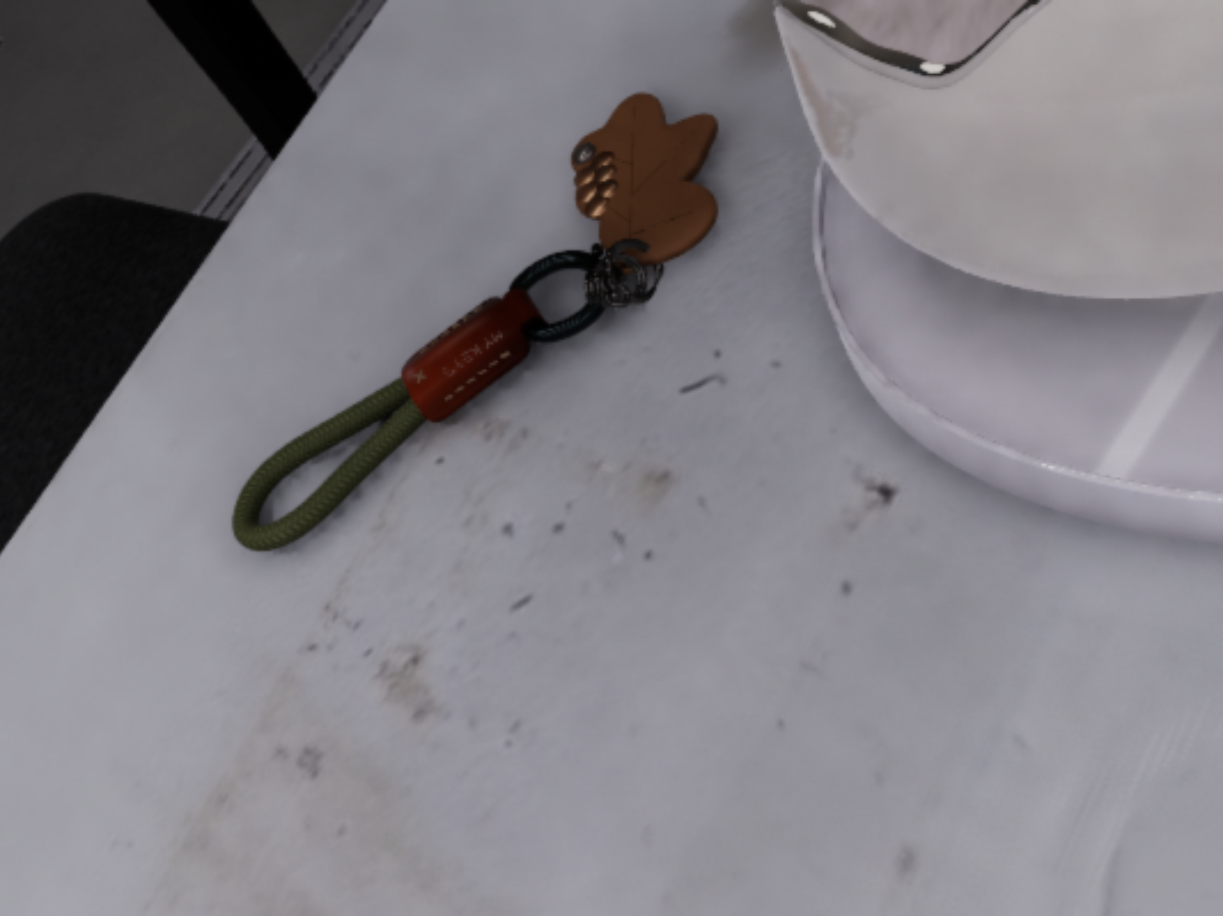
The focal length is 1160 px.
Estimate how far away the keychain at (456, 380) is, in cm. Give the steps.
True span ~ 15.7 cm
Opposite edges: (306, 534), (714, 117)
Span in the image = sqrt((714 - 306)**2 + (534 - 117)**2) = 583 px
Distance from the camera = focal length * true span / span in the image = 1160 * 15.7 / 583 = 31.2 cm
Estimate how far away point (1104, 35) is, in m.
0.15
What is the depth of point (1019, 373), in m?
0.22
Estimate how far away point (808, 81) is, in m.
0.20
